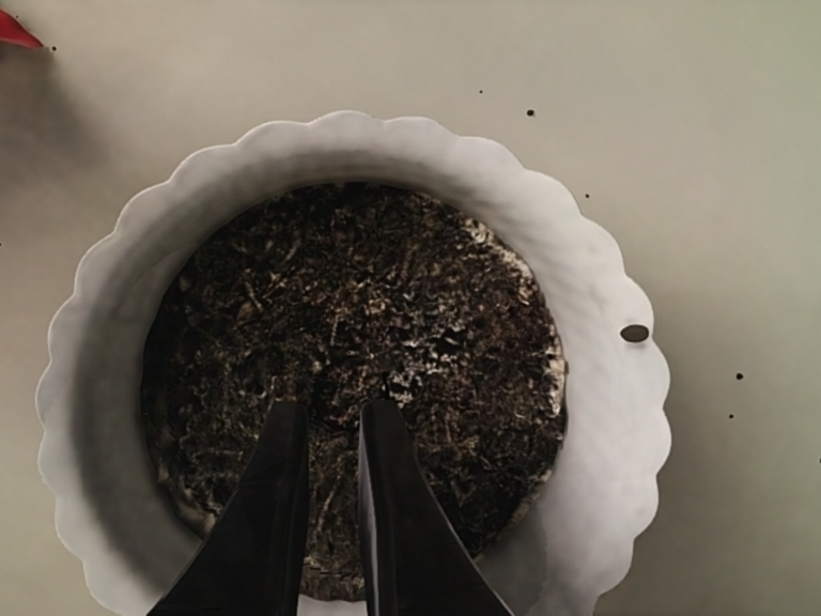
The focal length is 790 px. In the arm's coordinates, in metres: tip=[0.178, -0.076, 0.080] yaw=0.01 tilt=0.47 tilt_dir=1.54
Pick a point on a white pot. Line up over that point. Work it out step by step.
White pot: pixel (594, 325)
Where the gripper would land: (333, 386)
Gap right in the image ~ 0.053 m
Gap up in the image ~ 0.018 m
Image right, in the arm's axes = (cos(yaw), sin(yaw)) = (cos(0.01), sin(0.01)) = (1.000, 0.010)
Image up, in the arm's axes = (-sin(yaw), cos(yaw)) = (-0.010, 1.000)
Move = gap right * image right + gap up * image up = 0.053 * (1.000, 0.010) + 0.018 * (-0.010, 1.000) = (0.053, 0.019) m
Goal = tip + move = (0.178, -0.076) + (0.053, 0.019) = (0.231, -0.057) m
Distance to move = sqrt(0.053**2 + 0.019**2) = 0.056 m
Lined up before moving (within 0.02 m)? 0.056 >= 0.02, so no
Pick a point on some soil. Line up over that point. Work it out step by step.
Soil: pixel (424, 282)
Where the gripper would land: (333, 386)
Gap right in the image ~ 0.020 m
Gap up in the image ~ 0.024 m
Image right, in the arm's axes = (cos(yaw), sin(yaw)) = (cos(0.01), sin(0.01)) = (1.000, 0.010)
Image up, in the arm's axes = (-sin(yaw), cos(yaw)) = (-0.010, 1.000)
Move = gap right * image right + gap up * image up = 0.020 * (1.000, 0.010) + 0.024 * (-0.010, 1.000) = (0.020, 0.024) m
Goal = tip + move = (0.178, -0.076) + (0.020, 0.024) = (0.198, -0.052) m
Distance to move = sqrt(0.020**2 + 0.024**2) = 0.031 m
Lined up before moving (within 0.02 m)? 0.031 >= 0.02, so no
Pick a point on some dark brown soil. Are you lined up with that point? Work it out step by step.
Dark brown soil: pixel (287, 208)
Where the gripper would land: (333, 386)
Gap right in the image ~ -0.011 m
Gap up in the image ~ 0.041 m
Image right, in the arm's axes = (cos(yaw), sin(yaw)) = (cos(0.01), sin(0.01)) = (1.000, 0.010)
Image up, in the arm's axes = (-sin(yaw), cos(yaw)) = (-0.010, 1.000)
Move = gap right * image right + gap up * image up = -0.011 * (1.000, 0.010) + 0.041 * (-0.010, 1.000) = (-0.011, 0.041) m
Goal = tip + move = (0.178, -0.076) + (-0.011, 0.041) = (0.167, -0.035) m
Distance to move = sqrt((-0.011)**2 + 0.041**2) = 0.042 m
Lined up (within 0.02 m)? 0.042 >= 0.02, so no
